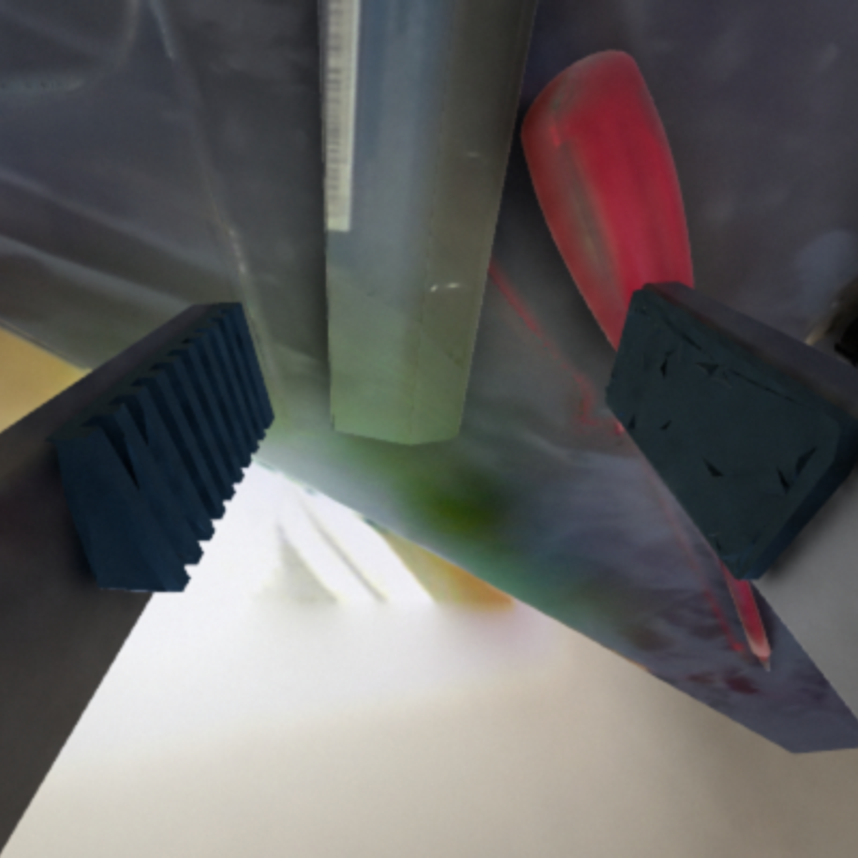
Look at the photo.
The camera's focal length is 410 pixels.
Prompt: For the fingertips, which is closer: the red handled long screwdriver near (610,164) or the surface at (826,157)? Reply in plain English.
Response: The red handled long screwdriver near (610,164) is closer.

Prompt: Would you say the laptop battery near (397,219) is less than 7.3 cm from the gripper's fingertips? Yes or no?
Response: Yes

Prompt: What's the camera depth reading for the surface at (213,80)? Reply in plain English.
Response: 11.4 cm from the camera.

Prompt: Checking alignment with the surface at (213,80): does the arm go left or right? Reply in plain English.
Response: Left for the surface at (213,80).

